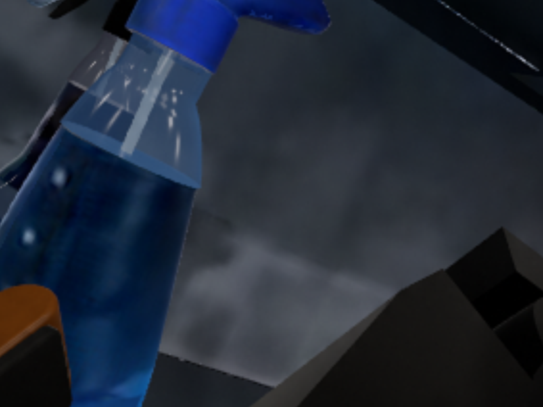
> Estimate the distance from the camera to the spot at pixel [70, 192].
6.8 inches.
> The spot at pixel [70, 166] is how far from the camera?
6.8 inches.
> What is the depth value of the spot at pixel [411, 381]?
1.0 inches.
> The spot at pixel [146, 208] and the spot at pixel [540, 16]: which one is nearer to the camera?
The spot at pixel [146, 208].
> How much distance separates the camera from the spot at pixel [83, 202]?
6.9 inches.
> How far from the camera would you say the spot at pixel [436, 354] is?
1.1 inches.
> How far is the spot at pixel [436, 354] away from the spot at pixel [146, 208]?
6.3 inches.
